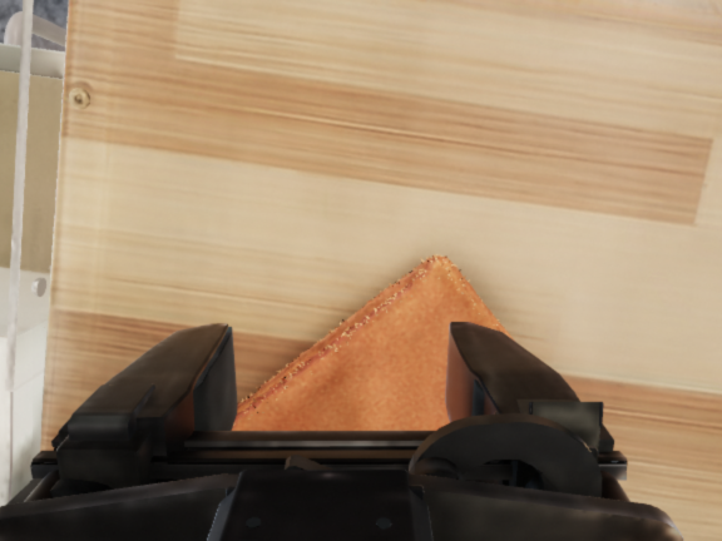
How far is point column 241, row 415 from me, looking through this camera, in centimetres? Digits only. 21.4
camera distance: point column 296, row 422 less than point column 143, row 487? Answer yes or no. No
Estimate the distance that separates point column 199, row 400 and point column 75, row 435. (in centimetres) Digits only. 2.3
